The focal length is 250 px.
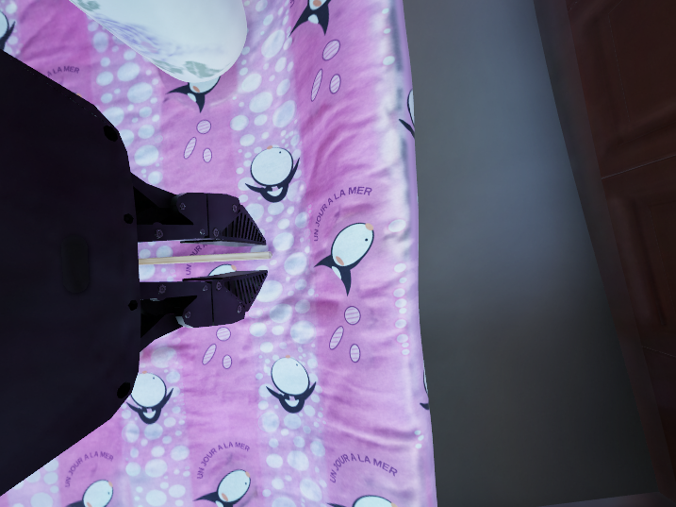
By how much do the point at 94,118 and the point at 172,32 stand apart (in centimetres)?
18.4

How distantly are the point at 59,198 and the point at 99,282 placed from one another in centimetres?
2.0

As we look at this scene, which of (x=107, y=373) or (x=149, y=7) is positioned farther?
(x=149, y=7)

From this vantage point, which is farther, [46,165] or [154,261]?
[154,261]

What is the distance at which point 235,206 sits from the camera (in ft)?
0.521

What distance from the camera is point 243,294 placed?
16.5cm

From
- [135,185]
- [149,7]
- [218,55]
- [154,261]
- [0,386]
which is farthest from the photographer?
[154,261]

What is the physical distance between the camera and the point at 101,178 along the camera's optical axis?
6.3 centimetres

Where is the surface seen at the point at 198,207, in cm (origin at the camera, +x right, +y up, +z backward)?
(-7.1, 2.2, -12.3)

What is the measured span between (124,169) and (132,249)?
0.074ft

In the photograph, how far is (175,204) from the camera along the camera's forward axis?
10.8cm

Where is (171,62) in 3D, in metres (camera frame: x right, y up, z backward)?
(-0.141, 0.157, -0.208)

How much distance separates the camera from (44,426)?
0.161 feet

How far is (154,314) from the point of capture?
101mm

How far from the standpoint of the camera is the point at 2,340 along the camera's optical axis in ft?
0.144

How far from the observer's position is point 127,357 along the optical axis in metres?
0.067
